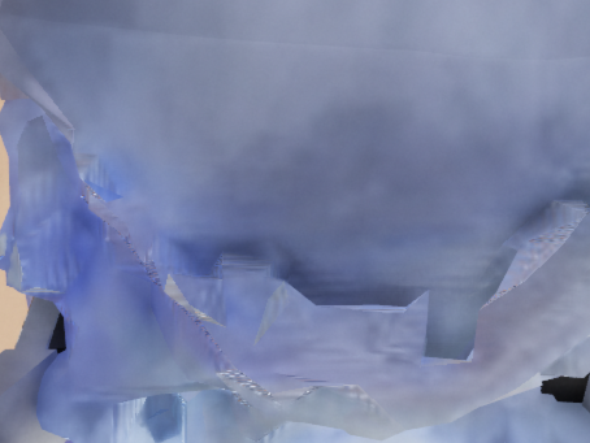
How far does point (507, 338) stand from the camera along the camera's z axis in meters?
0.086

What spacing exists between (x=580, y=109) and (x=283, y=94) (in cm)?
3.0

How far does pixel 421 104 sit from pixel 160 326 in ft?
0.168

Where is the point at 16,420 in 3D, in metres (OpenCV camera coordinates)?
(-0.040, 0.028, 0.135)

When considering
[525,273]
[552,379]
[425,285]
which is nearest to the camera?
[525,273]

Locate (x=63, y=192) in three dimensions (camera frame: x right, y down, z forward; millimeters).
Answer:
(-33, -4, 133)

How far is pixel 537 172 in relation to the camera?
95 millimetres

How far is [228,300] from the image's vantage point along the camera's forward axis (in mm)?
102

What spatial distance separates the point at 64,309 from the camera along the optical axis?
0.134 m

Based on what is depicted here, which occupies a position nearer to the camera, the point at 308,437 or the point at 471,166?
the point at 471,166

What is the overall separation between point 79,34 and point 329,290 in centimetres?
4.1

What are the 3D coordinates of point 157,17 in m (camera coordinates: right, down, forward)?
(-0.014, -0.020, 0.092)

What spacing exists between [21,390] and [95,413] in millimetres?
11

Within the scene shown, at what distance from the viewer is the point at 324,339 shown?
0.093 meters

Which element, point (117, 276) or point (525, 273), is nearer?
point (525, 273)

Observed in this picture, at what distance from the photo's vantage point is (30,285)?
4.91 inches

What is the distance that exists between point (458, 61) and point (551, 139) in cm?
1.3

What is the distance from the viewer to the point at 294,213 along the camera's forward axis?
106mm

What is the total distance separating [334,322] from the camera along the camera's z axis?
0.093 metres

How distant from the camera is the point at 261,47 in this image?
0.302 feet

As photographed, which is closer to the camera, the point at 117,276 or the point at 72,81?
the point at 72,81

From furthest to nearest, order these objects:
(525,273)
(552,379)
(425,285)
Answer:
(552,379) > (425,285) > (525,273)
